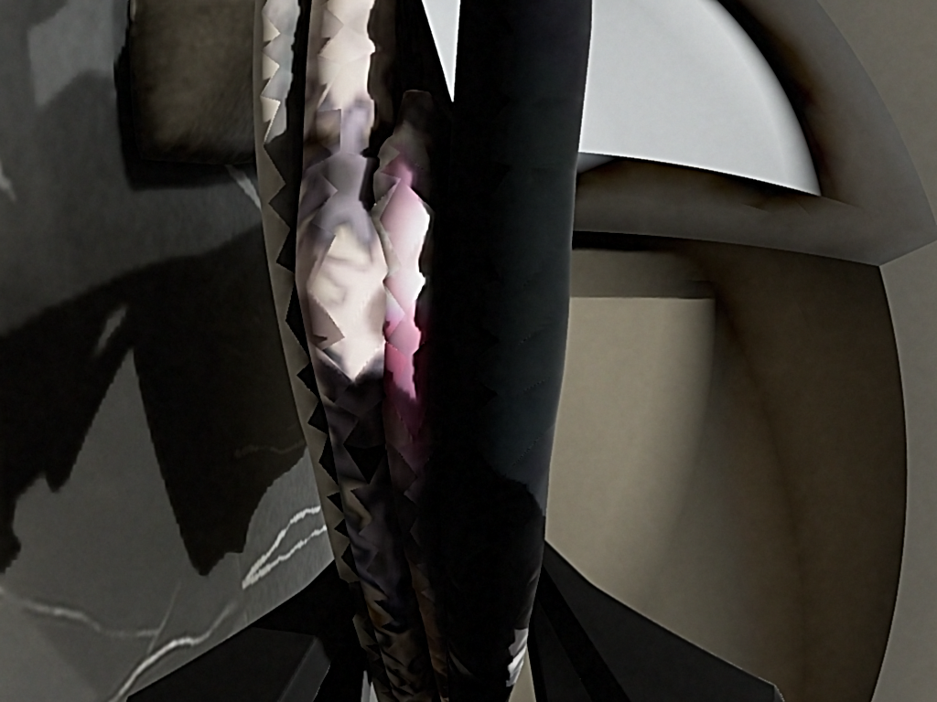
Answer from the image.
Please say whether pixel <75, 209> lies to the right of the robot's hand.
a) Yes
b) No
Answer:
b
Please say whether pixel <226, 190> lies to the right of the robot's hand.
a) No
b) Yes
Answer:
a
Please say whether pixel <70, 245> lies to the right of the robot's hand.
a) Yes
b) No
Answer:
b
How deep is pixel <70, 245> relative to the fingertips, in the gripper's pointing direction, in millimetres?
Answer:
22 mm
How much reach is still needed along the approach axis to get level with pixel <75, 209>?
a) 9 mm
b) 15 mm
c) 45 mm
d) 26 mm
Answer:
d
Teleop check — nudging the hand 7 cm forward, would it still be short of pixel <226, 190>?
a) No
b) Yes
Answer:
b
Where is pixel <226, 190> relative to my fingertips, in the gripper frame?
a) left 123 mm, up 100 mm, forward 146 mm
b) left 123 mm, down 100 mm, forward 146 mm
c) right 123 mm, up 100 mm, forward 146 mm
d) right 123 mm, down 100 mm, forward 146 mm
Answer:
a
